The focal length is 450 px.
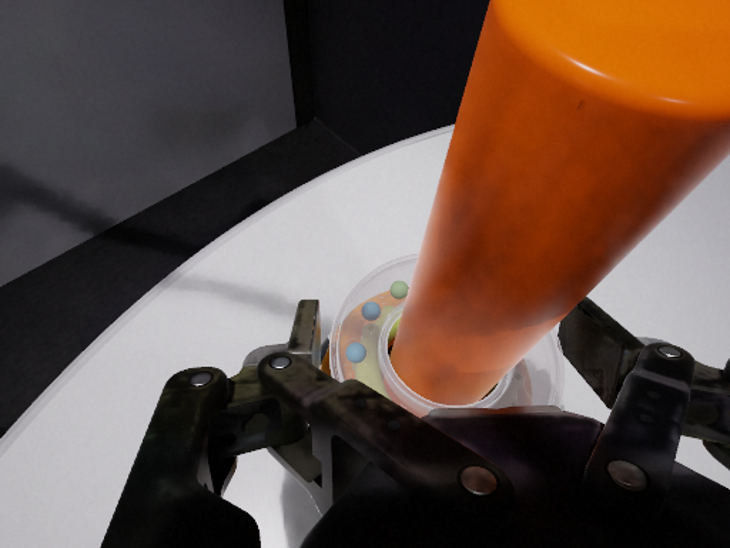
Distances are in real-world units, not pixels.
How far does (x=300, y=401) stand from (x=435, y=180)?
0.23 m

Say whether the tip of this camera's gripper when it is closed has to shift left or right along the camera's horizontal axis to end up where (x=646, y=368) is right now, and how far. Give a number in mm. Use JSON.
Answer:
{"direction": "right", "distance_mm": 42}

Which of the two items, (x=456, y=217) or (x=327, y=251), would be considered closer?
(x=456, y=217)

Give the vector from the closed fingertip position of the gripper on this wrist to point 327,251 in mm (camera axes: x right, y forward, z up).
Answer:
(-50, 97, 26)

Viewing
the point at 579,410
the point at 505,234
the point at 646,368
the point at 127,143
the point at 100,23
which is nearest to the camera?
the point at 505,234

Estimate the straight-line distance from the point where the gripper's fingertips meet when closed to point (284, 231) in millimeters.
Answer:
136

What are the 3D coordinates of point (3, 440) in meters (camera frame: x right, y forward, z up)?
(-0.167, 0.208, -0.077)

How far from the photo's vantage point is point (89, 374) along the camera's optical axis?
22.6cm

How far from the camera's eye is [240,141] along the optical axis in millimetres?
1789

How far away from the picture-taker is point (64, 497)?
0.642 ft

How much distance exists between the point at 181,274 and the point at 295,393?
183mm

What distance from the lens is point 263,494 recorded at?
199 millimetres

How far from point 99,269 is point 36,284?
0.19 metres

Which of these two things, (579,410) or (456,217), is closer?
(456,217)

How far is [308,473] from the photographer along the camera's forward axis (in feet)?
0.36

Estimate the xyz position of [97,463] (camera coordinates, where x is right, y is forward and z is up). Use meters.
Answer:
(-0.121, 0.204, -0.085)

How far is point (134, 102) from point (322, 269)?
142.3 centimetres

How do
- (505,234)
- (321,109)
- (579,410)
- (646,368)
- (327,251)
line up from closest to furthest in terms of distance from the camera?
(505,234), (646,368), (579,410), (327,251), (321,109)

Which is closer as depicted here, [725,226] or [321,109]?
[725,226]

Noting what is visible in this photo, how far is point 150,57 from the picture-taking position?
1.34 metres

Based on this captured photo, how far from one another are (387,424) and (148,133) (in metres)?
1.66

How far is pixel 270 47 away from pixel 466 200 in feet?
5.77

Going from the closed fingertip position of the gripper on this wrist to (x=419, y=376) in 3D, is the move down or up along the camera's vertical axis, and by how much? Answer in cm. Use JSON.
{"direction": "down", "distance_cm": 1.9}

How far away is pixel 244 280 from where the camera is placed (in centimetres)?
25.9

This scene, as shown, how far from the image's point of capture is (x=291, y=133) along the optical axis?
6.355 ft

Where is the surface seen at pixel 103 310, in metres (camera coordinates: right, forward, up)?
(-0.836, 1.439, -0.116)

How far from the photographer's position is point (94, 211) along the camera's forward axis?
60.59 inches
